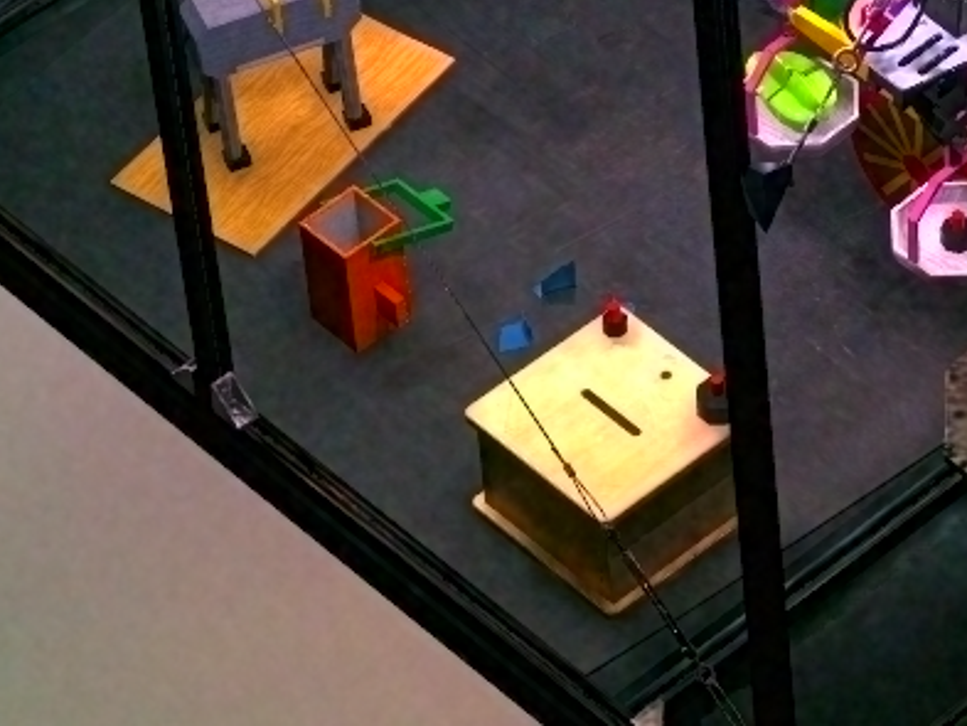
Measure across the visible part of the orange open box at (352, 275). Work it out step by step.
Actual size ≈ 12.4 cm
Edges: (326, 329), (399, 179)
Size in the image = √((399 − 326)² + (329 − 179)²) = 167 px
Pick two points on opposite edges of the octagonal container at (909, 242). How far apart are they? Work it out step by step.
Actual size ≈ 10.2 cm
Edges: (955, 150), (955, 285)
Size in the image = 285 − 150 = 135 px
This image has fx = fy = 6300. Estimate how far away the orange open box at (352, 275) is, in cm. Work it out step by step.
Distance = focal length × actual size ÷ size in the image = 6300 × 12.4 ÷ 167 = 467.8 cm
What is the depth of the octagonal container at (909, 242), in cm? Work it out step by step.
Distance = focal length × actual size ÷ size in the image = 6300 × 10.2 ÷ 135 = 476.0 cm
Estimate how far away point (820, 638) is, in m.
4.46
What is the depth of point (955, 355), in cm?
464.8
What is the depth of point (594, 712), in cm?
439.4
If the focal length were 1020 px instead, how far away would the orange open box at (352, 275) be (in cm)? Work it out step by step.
Distance = focal length × actual size ÷ size in the image = 1020 × 12.4 ÷ 167 = 75.7 cm
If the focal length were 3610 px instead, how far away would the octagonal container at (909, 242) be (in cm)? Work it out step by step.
Distance = focal length × actual size ÷ size in the image = 3610 × 10.2 ÷ 135 = 272.8 cm
